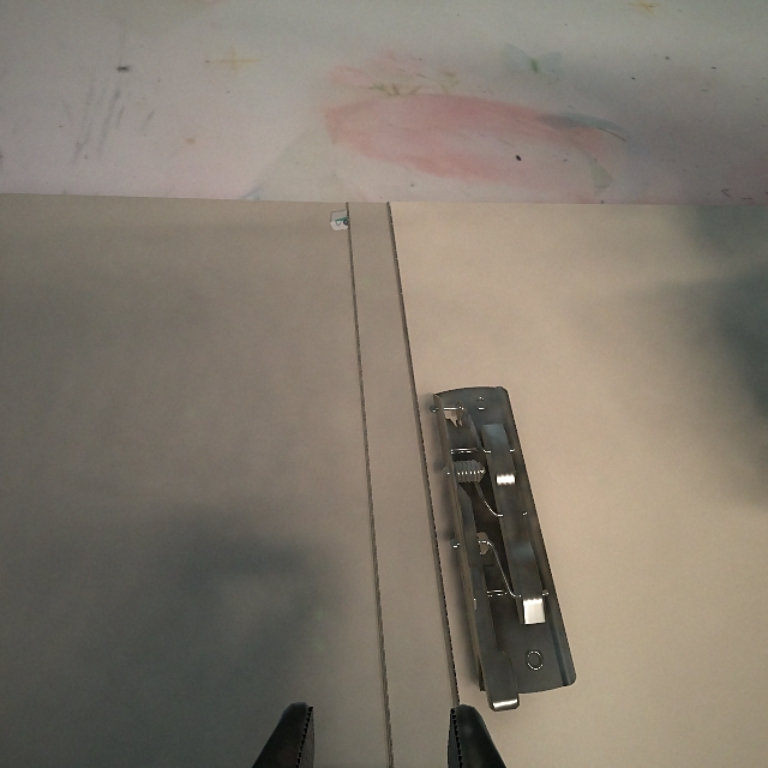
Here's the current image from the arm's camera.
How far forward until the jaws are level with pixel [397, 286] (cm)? Pixel [397, 286] is 14.1 centimeters ahead.
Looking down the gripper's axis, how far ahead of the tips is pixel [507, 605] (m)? Looks like 0.056 meters.
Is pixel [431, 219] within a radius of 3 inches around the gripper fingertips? Nope
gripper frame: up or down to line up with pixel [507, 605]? The gripper should go down.
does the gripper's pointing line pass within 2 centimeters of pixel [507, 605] Nope
